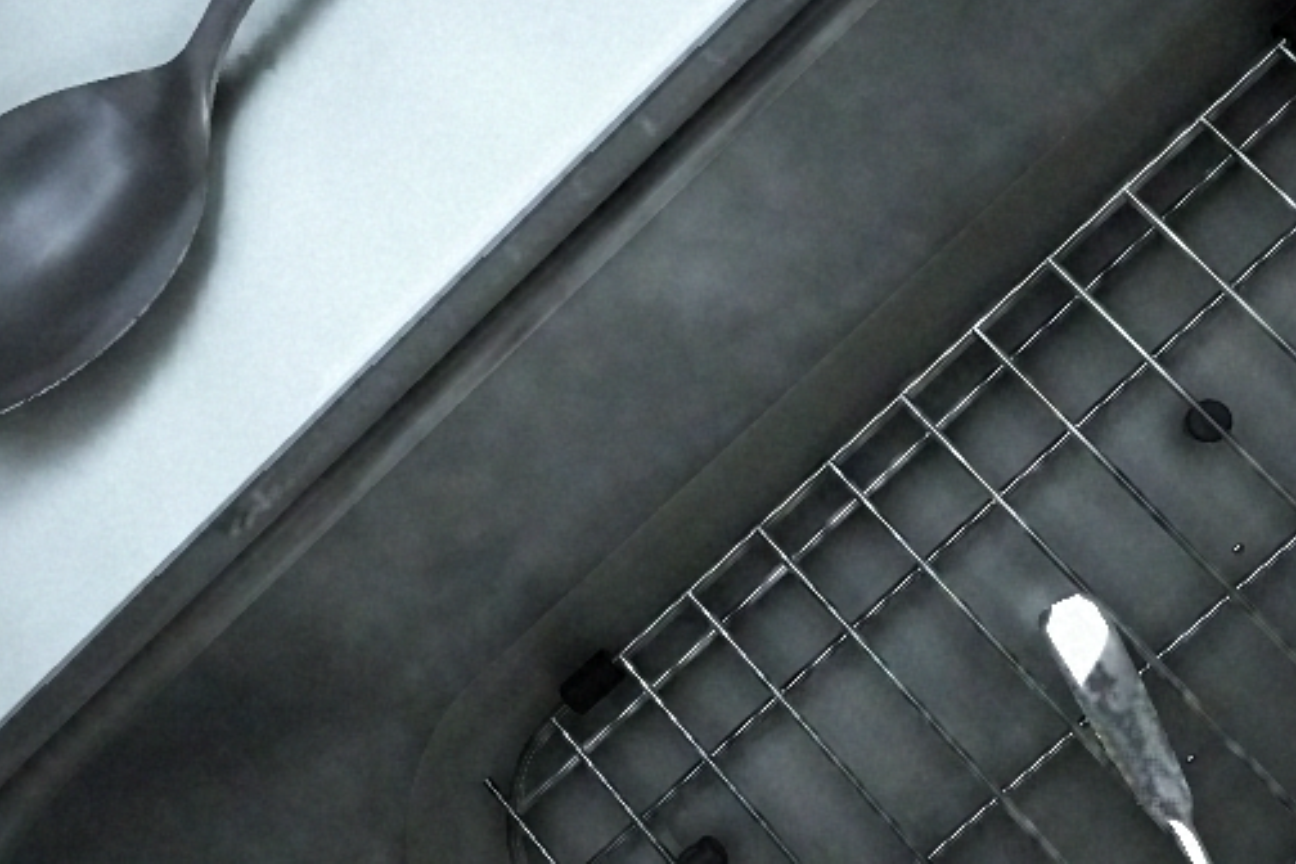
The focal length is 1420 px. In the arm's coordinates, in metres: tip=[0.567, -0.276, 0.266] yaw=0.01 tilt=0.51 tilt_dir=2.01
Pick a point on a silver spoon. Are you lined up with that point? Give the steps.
Silver spoon: at (109, 173)
Spot straight below the gripper: (904, 530)
Offset right in the picture ~ -0.100 m
Offset up in the picture ~ 0.055 m
Picture right, in the arm's axes = (cos(yaw), sin(yaw)) = (cos(0.01), sin(0.01)) = (1.000, 0.010)
Picture up, in the arm's axes = (-sin(yaw), cos(yaw)) = (-0.010, 1.000)
Move = offset right * picture right + offset up * picture up = -0.100 * (1.000, 0.010) + 0.055 * (-0.010, 1.000) = (-0.101, 0.054) m
New position = tip + move = (0.567, -0.276) + (-0.101, 0.054) = (0.466, -0.222) m
Length of the move = sqrt((-0.101)**2 + 0.054**2) = 0.115 m
Lined up (within 0.02 m)? 0.115 >= 0.02, so no
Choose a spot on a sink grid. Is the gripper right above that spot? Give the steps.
Sink grid: at (708, 849)
Spot straight below the gripper: (904, 530)
Offset right in the picture ~ -0.053 m
Offset up in the picture ~ -0.089 m
Picture right, in the arm's axes = (cos(yaw), sin(yaw)) = (cos(0.01), sin(0.01)) = (1.000, 0.010)
Picture up, in the arm's axes = (-sin(yaw), cos(yaw)) = (-0.010, 1.000)
Move = offset right * picture right + offset up * picture up = -0.053 * (1.000, 0.010) + (-0.089) * (-0.010, 1.000) = (-0.052, -0.090) m
New position = tip + move = (0.567, -0.276) + (-0.052, -0.090) = (0.515, -0.366) m
Length of the move = sqrt((-0.052)**2 + (-0.090)**2) = 0.104 m
Lined up (within 0.02 m)? 0.104 >= 0.02, so no
